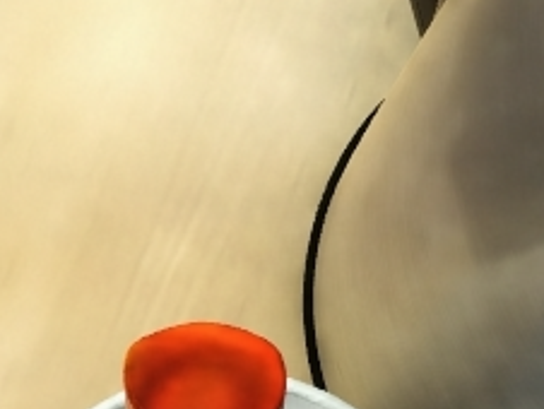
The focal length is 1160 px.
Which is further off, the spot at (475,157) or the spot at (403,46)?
the spot at (403,46)
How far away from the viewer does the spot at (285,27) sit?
307 mm
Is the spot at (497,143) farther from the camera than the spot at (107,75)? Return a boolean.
false
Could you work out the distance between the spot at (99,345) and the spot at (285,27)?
96 mm
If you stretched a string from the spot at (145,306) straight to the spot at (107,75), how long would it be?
62 mm
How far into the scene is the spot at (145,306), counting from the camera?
284 mm
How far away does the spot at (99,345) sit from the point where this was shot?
281 mm
